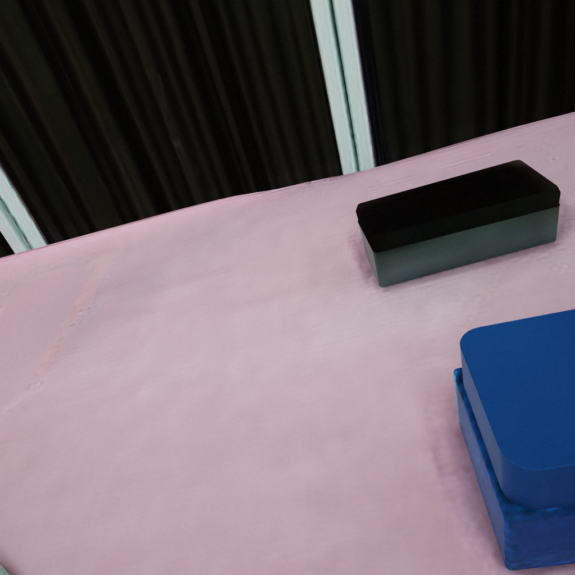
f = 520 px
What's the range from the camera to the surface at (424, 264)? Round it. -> around 12 inches
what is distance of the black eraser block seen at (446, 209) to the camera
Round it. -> around 12 inches
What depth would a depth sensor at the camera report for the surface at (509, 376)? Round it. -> around 7 inches
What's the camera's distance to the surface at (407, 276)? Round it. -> around 13 inches
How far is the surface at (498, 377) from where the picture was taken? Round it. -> around 7 inches
